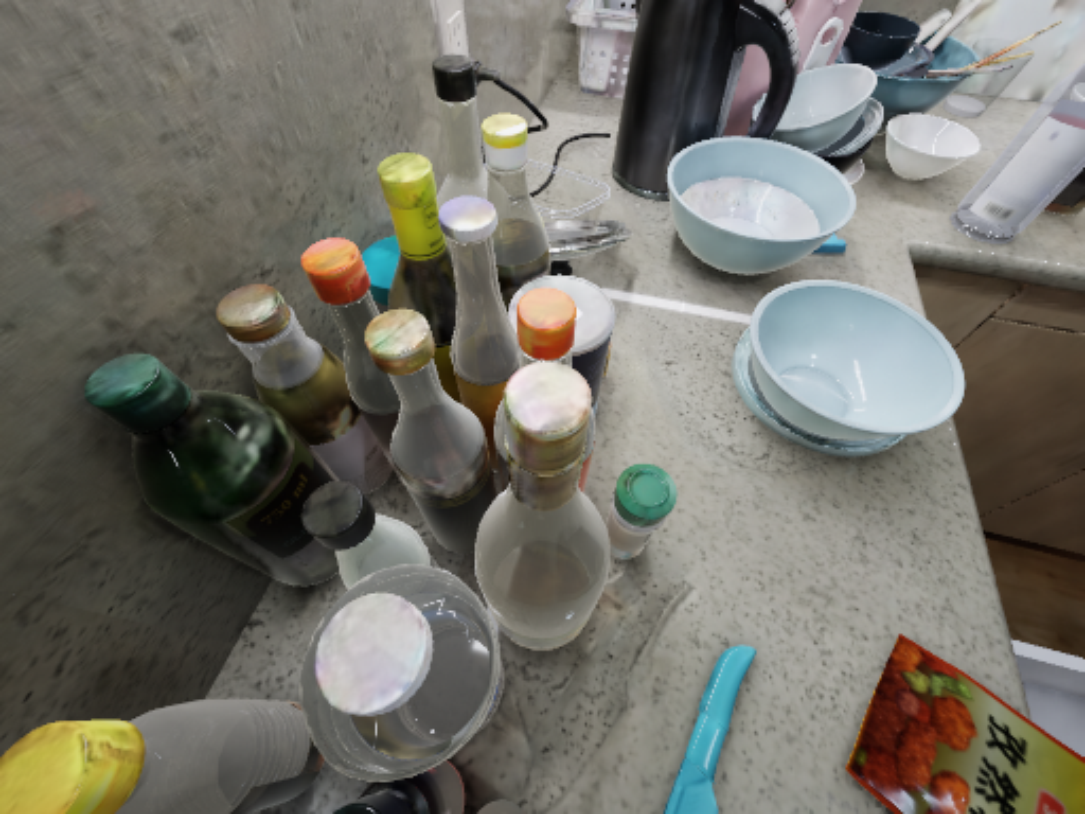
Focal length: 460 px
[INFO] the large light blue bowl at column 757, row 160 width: 209 millimeters
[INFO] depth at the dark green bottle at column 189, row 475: 243 millimeters
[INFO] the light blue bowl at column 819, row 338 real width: 189 millimeters
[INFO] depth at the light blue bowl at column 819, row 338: 507 millimeters
